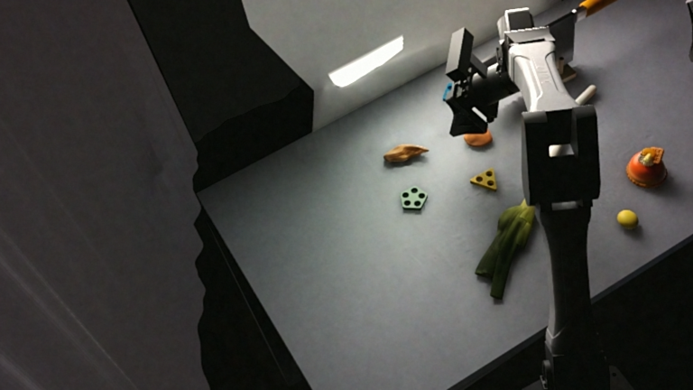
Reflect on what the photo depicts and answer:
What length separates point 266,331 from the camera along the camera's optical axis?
1759 millimetres

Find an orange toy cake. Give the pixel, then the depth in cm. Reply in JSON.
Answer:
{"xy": [646, 168], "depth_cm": 130.2}

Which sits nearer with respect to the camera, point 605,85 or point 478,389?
point 605,85

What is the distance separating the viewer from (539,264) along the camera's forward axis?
4.142ft

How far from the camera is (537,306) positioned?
1217 millimetres

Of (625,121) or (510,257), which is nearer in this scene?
(510,257)

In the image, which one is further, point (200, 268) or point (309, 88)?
point (200, 268)

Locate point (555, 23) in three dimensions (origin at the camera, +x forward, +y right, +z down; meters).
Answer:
(1.405, 0.387, -0.318)

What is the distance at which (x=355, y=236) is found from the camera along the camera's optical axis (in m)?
1.350

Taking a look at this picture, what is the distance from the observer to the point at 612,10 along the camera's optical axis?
1608 mm

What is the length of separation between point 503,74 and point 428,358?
466 mm

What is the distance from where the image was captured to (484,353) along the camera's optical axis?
1182 millimetres

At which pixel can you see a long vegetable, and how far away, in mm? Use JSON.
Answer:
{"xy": [496, 260], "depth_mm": 1260}

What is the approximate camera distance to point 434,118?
1.493 meters

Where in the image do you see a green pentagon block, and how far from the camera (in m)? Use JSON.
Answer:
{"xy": [411, 199], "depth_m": 1.370}

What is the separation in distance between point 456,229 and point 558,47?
1.398 ft

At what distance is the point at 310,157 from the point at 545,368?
2.113 ft

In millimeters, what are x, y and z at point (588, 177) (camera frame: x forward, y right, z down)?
(962, 307, -22)

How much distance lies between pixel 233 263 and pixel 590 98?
0.772 meters

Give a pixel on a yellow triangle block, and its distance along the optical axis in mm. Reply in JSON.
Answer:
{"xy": [486, 181], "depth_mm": 1372}

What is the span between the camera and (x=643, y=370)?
74.61 inches
